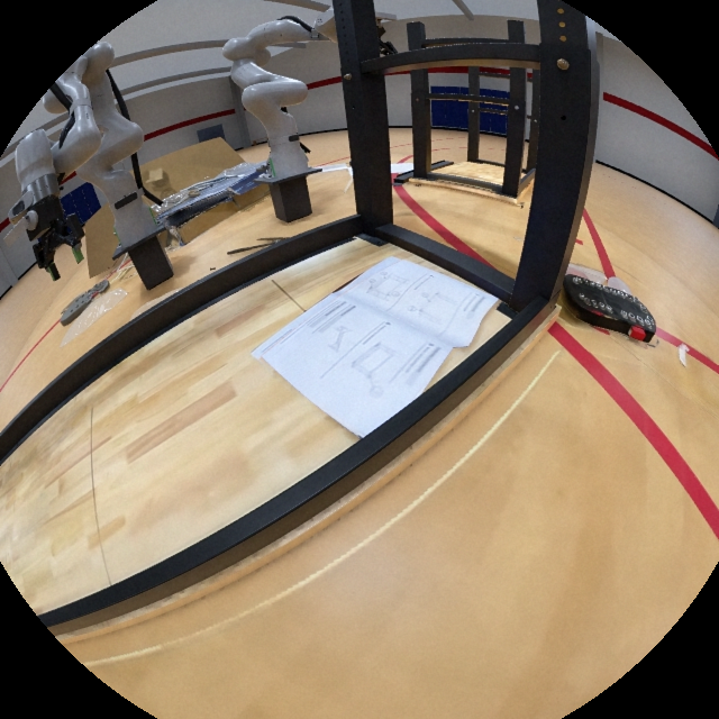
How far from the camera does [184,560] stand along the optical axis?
0.201 meters

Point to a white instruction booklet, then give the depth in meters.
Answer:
[357,366], 0.432 meters

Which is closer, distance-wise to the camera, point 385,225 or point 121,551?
point 121,551

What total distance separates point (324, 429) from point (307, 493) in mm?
120

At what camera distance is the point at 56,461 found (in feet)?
1.074

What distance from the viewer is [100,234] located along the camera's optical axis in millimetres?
1015

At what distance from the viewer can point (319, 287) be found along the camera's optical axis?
59.9cm

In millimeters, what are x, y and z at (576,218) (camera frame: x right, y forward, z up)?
(342, 315, 222)

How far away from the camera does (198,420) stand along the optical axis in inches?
15.34

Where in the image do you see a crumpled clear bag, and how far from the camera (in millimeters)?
(88, 319), 736 millimeters

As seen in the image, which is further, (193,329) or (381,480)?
(193,329)

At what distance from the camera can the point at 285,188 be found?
36.25 inches

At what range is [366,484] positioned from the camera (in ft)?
1.023

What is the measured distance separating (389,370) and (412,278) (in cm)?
26.0

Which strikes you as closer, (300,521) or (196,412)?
(300,521)

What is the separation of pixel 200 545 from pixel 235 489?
103mm

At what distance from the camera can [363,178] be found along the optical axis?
635 millimetres

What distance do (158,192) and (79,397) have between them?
57.32 inches

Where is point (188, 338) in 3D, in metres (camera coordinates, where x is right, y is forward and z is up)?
(-0.366, 0.530, 0.044)
